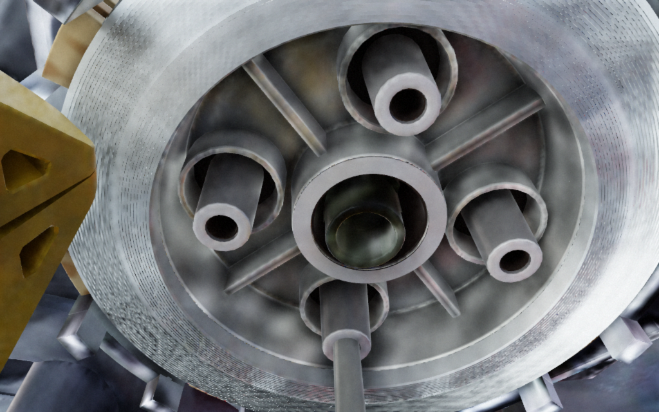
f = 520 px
<question>In the actual world, the long silver bolt seen at (351, 364) is how far from the point at (64, 364), in meters? Just the number.</question>
<answer>0.112</answer>
<question>Find the distance between the long silver bolt seen at (351, 364) and the camera. (in meters) Just the number.</question>
<answer>0.098</answer>
<question>how far away is the point at (273, 129) from the camera in this shot
(in meters) Just the number.</question>
<answer>0.100</answer>
<question>What is the depth value of the point at (80, 11), in meters? Just the number.</question>
<answer>0.068</answer>
